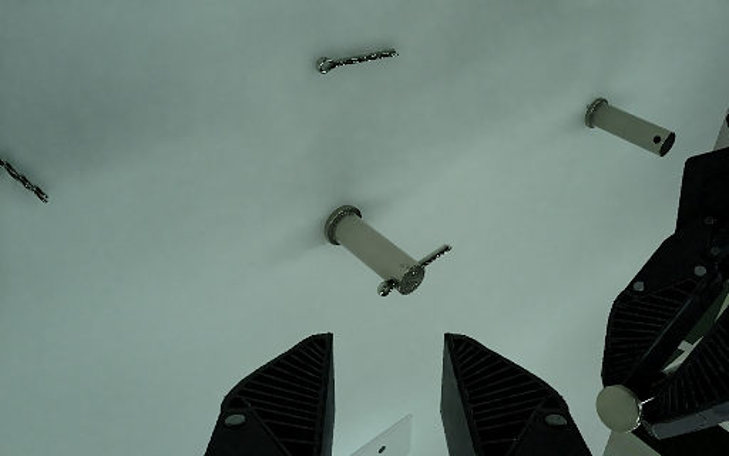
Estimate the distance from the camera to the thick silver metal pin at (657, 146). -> Looks like 491 millimetres.
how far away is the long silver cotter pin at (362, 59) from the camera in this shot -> It's roughly 346 millimetres from the lens.
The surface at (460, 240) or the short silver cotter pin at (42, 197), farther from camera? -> The surface at (460, 240).
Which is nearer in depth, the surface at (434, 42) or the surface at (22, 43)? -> Closer: the surface at (22, 43)
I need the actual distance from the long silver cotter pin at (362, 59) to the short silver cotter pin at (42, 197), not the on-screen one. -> They're about 167 millimetres apart.
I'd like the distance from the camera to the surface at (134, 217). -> It's about 309 millimetres away.
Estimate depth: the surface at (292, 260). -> Maybe 393 millimetres.
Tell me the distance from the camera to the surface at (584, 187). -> Roughly 591 millimetres.
